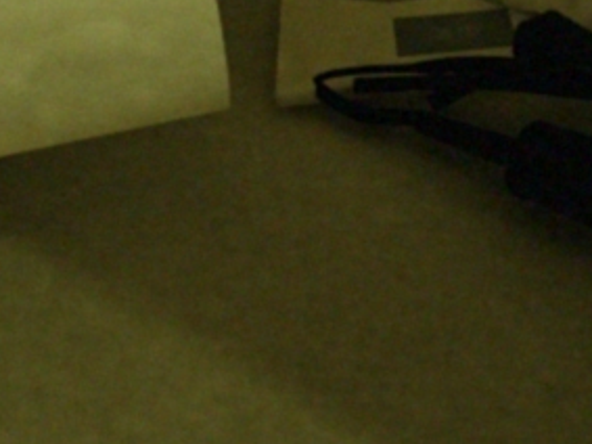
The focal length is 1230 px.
1. Along the viewing direction, how far away is the spot at <298, 78>? Tell me briefly.
0.467 m or so.
2. distance from camera to the spot at <417, 120>? Tell me briefly.
Estimated at 0.440 m.
3. How much larger is the depth of the flat beige rectangle located at <373, 40> than that of the spot at <233, 181>? Tell me briefly.
By about 0.067 m.
4. The spot at <281, 5> further away than the spot at <480, 417>? Answer yes or no.
Yes.
5. please estimate depth for the spot at <469, 315>
Tell me briefly.
Depth: 0.373 m.
6. Does the spot at <304, 367> sit beyond the 0.2 m mark from the camera? Answer yes or no.
Yes.
